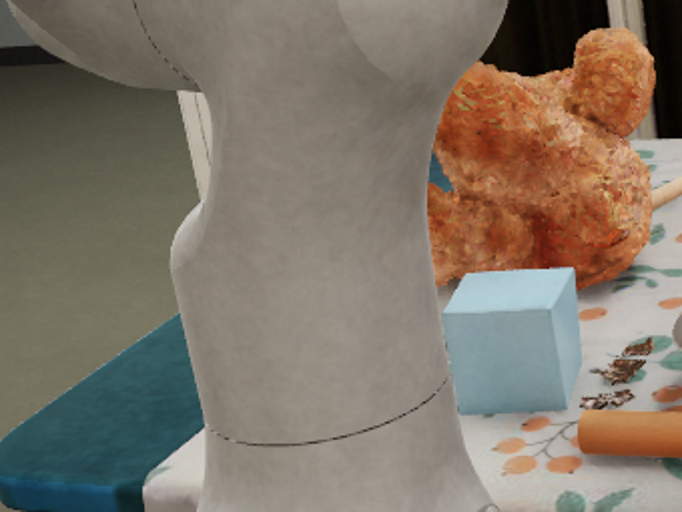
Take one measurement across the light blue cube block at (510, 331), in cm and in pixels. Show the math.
Physical span ≈ 9.5 cm
Opposite edges: (507, 271), (516, 413)
Span in the image = √((516 − 507)² + (413 − 271)²) = 142 px
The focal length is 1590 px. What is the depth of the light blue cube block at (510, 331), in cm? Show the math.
Distance from the camera = focal length × physical span ÷ span in the image = 1590 × 9.5 ÷ 142 = 106.4 cm
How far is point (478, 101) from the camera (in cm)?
103.7
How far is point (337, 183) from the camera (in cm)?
61.6
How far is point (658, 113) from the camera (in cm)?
191.7
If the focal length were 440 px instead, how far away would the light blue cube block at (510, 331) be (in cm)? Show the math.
Distance from the camera = focal length × physical span ÷ span in the image = 440 × 9.5 ÷ 142 = 29.4 cm
